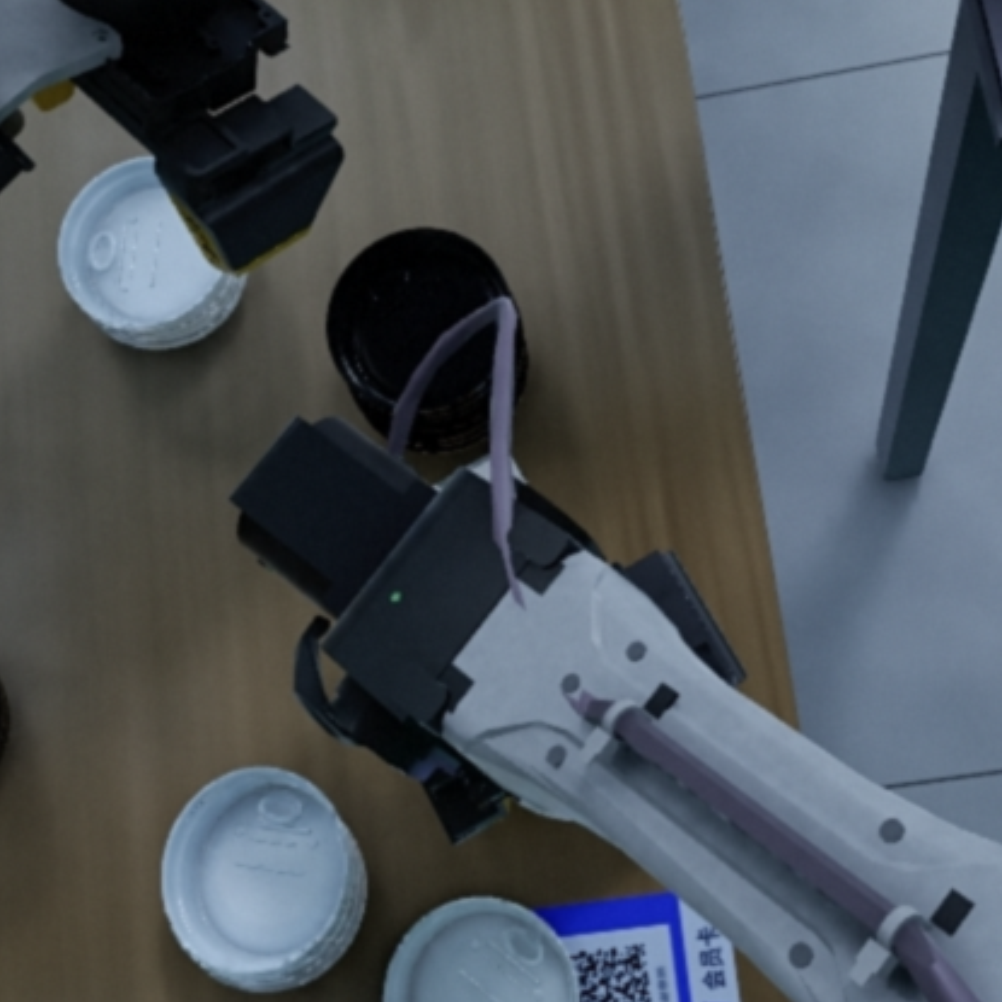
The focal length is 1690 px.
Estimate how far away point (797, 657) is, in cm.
178.5
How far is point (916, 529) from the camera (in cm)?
180.0
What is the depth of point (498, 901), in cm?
71.8
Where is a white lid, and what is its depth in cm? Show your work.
Position in the image: (288, 884)
Edges: (255, 767), (255, 973)
Apparent size = 973 - 767 = 206 px
Physical size: about 8.3 cm
Distance from the camera = focal length * physical size / apparent size = 1690 * 8.3 / 206 = 68.1 cm
